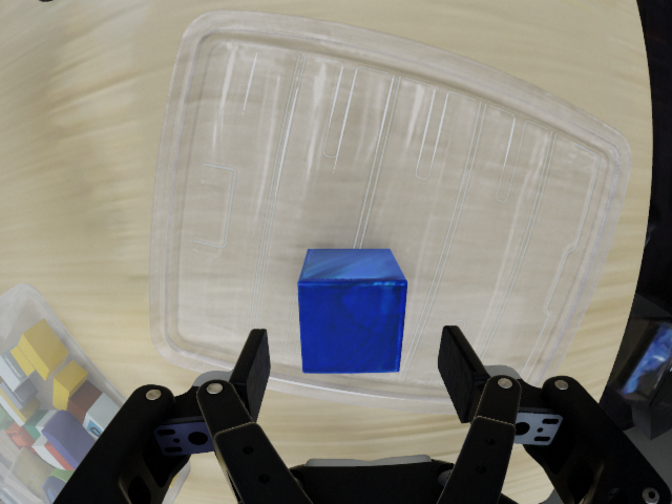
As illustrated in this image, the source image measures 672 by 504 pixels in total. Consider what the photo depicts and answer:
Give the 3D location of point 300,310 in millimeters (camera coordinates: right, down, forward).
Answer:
(-16, 26, 150)

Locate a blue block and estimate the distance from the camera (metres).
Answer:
(333,296), 0.148 metres

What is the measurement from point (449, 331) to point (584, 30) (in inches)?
8.99

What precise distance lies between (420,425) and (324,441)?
0.260 feet

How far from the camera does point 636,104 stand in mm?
167

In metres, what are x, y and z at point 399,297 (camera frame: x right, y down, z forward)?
(0.028, 0.020, 0.148)

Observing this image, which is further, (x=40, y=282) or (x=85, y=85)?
(x=40, y=282)

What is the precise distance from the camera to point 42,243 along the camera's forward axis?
0.200 m

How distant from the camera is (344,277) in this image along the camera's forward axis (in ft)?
0.494

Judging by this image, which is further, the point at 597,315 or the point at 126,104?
the point at 597,315

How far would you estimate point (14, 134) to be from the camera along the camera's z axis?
0.174 m

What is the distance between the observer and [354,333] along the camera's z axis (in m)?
0.153

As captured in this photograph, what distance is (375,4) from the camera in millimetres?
159

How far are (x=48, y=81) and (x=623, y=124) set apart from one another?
0.427 metres

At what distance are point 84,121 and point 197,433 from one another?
0.215 m

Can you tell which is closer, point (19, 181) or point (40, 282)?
point (19, 181)

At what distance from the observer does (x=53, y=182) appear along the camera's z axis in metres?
0.187

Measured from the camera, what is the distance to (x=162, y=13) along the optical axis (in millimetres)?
156
